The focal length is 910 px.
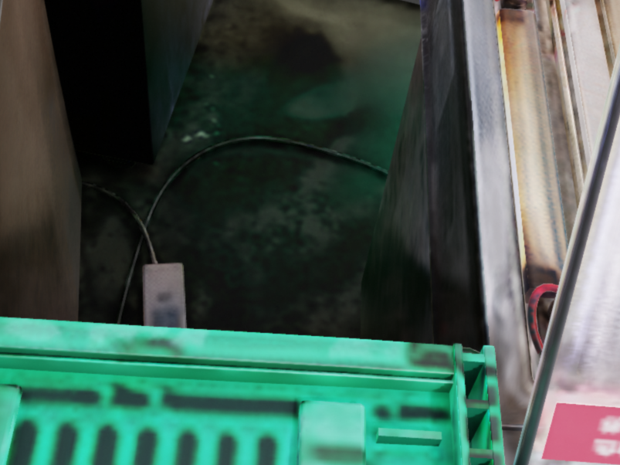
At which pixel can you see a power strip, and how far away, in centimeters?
[160,310], 110.6 centimeters

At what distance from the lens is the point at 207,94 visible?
4.464ft

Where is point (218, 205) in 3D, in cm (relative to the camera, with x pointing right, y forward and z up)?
(-12.5, 124.9, 3.8)

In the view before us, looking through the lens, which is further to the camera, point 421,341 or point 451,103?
point 421,341

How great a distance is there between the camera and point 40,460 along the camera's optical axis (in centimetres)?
33.9

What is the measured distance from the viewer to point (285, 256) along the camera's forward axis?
1.211 m

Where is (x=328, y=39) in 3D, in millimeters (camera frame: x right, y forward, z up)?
(30, 1445, 307)

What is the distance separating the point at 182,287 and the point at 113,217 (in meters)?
0.169

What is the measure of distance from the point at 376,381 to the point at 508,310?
0.116 metres

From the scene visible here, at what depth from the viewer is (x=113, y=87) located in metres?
1.084

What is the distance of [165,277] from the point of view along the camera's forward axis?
113.1 centimetres

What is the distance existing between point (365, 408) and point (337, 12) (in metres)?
1.205

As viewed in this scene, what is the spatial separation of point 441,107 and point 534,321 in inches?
7.13

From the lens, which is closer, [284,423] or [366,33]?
[284,423]

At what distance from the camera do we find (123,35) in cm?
101.2

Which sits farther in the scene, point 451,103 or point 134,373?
point 451,103

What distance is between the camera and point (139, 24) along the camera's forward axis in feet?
3.261

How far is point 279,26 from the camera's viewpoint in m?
1.454
